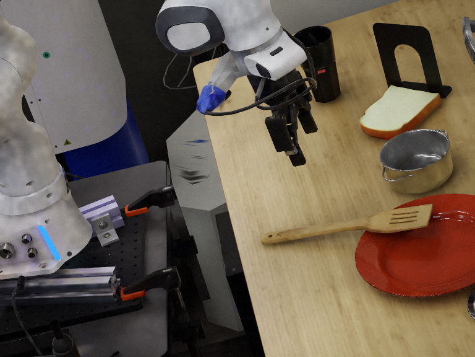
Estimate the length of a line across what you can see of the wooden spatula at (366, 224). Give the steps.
Physical size ≈ 29.7 cm
Edge pixels: (262, 243), (431, 214)
Size in the image = √((431 - 262)² + (243 - 214)²) = 171 px
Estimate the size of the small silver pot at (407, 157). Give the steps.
Physical size ≈ 11.5 cm
Edge pixels: (382, 167), (450, 155)
Size in the image = √((450 - 382)² + (167 - 155)²) = 69 px
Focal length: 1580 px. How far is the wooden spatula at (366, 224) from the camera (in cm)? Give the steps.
Depth = focal length · physical size / size in the image = 1580 · 29.7 / 171 = 274.4 cm
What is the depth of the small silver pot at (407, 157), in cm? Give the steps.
Depth = focal length · physical size / size in the image = 1580 · 11.5 / 69 = 263.3 cm
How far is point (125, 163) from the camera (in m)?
3.58
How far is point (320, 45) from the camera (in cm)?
287.9
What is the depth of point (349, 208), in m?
2.66
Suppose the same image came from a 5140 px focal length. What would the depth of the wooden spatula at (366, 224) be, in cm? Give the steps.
Depth = focal length · physical size / size in the image = 5140 · 29.7 / 171 = 892.7 cm
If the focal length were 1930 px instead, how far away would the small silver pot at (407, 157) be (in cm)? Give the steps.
Depth = focal length · physical size / size in the image = 1930 · 11.5 / 69 = 321.7 cm
